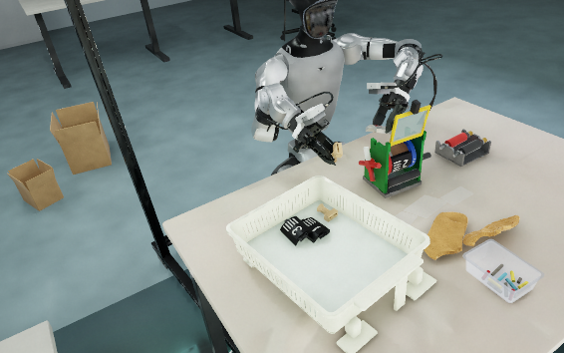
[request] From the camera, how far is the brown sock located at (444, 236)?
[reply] 100.2 centimeters
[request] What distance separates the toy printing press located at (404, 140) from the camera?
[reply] 109.0 centimeters
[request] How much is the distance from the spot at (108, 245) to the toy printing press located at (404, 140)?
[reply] 177.9 centimeters
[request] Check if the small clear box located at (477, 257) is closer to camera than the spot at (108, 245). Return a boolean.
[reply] true
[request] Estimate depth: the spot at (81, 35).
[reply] 143.7 centimeters
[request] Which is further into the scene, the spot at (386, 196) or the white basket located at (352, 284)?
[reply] the spot at (386, 196)
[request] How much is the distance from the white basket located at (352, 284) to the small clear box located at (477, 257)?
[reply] 29.2 centimeters
